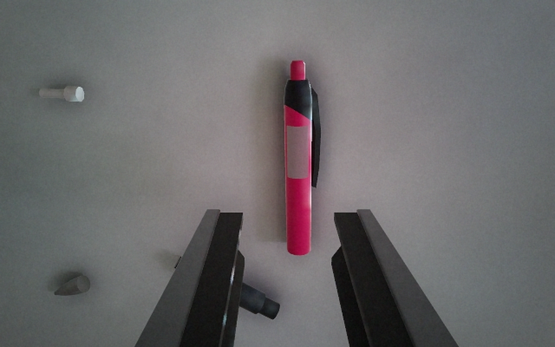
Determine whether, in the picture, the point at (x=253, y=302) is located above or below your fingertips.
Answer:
below
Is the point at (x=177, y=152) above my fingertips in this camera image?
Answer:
yes
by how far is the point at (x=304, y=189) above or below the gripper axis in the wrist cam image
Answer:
3 mm up
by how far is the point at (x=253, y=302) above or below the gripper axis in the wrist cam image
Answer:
55 mm down
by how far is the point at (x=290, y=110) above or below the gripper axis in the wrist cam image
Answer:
36 mm up
